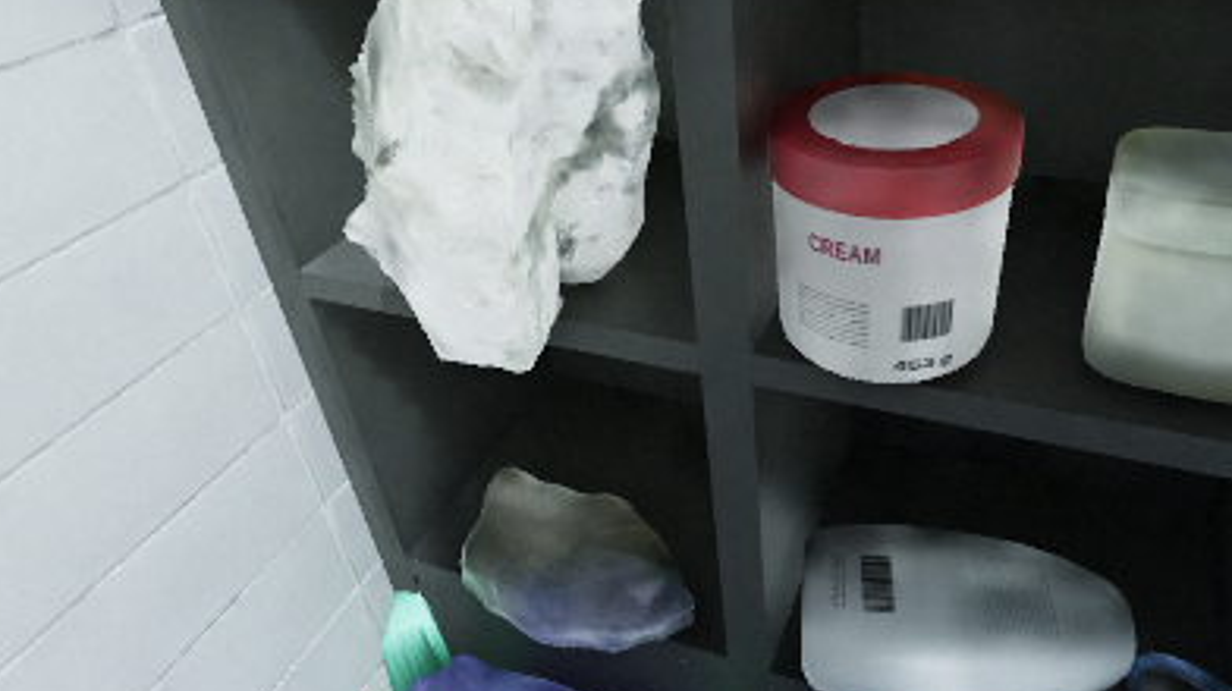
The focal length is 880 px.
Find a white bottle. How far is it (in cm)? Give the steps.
Pixel: (897, 617)
Opposite edges: (802, 620), (1130, 620)
Span in the image = 1130 − 802 = 328 px
True span ≈ 17.0 cm
Distance from the camera = focal length × true span / span in the image = 880 × 17.0 / 328 = 45.6 cm
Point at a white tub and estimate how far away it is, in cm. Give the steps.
Pixel: (891, 290)
Opposite edges: (779, 281), (995, 287)
Span in the image = √((995 − 779)² + (287 − 281)²) = 216 px
True span ≈ 8.3 cm
Distance from the camera = focal length × true span / span in the image = 880 × 8.3 / 216 = 33.8 cm
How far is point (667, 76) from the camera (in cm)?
54.5
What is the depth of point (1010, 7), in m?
0.45
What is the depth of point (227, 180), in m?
0.44
